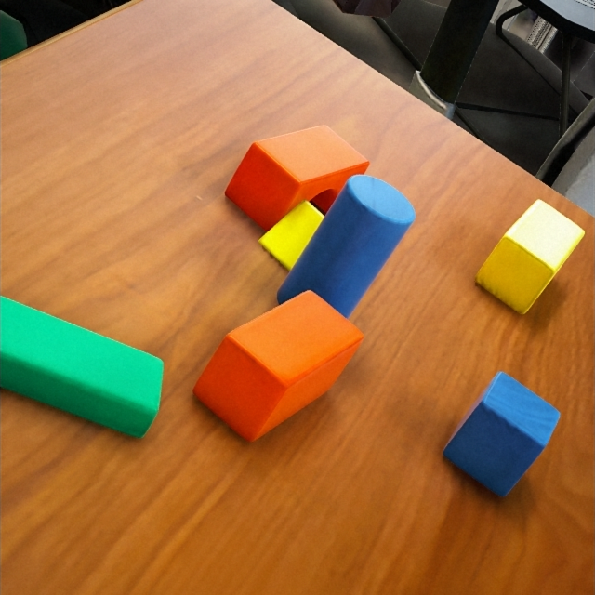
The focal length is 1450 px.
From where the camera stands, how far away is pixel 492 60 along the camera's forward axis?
158.6 cm

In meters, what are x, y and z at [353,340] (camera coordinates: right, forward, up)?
(0.021, 0.531, -0.016)

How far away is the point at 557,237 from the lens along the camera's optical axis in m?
0.690

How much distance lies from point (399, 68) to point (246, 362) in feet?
3.209

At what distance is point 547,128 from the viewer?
1.521m

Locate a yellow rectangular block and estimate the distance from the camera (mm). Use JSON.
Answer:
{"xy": [532, 245], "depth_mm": 669}

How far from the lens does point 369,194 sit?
55.7 cm

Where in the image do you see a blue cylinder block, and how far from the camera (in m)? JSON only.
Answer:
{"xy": [357, 243], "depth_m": 0.555}

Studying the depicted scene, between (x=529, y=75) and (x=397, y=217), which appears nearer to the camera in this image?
(x=397, y=217)

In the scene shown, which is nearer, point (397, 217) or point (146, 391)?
point (146, 391)

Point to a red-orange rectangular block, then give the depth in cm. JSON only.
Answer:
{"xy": [257, 392], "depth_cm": 49.6}

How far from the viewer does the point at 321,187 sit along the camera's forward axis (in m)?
0.627

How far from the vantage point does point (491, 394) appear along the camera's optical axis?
54.7cm

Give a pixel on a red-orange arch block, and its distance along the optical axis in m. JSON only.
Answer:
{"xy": [324, 162], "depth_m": 0.632}

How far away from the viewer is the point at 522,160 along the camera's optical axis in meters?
1.421

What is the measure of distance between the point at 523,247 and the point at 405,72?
2.601 ft

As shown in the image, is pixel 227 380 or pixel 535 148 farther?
pixel 535 148

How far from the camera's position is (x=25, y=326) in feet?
1.543

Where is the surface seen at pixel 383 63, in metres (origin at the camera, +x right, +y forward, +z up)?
(0.084, 1.423, 0.229)

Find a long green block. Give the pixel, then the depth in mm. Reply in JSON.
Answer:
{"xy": [34, 338], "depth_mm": 468}

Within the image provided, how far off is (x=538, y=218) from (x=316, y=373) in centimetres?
22.5

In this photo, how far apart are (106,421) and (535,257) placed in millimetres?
264
